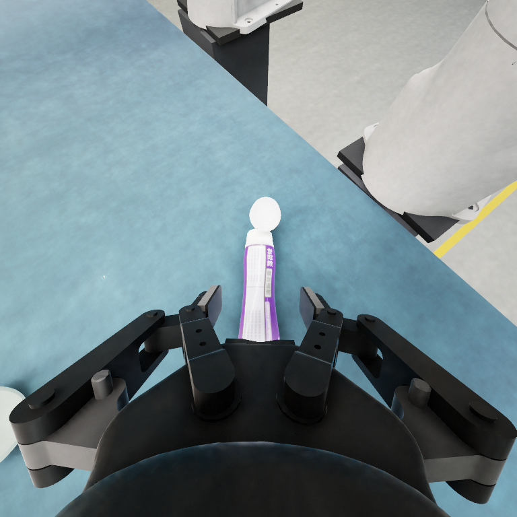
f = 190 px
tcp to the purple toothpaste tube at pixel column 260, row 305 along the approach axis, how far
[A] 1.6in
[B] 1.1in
[B]
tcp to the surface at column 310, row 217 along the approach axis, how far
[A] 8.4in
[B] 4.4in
[B]
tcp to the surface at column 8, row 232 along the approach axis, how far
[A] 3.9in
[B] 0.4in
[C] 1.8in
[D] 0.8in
[A]
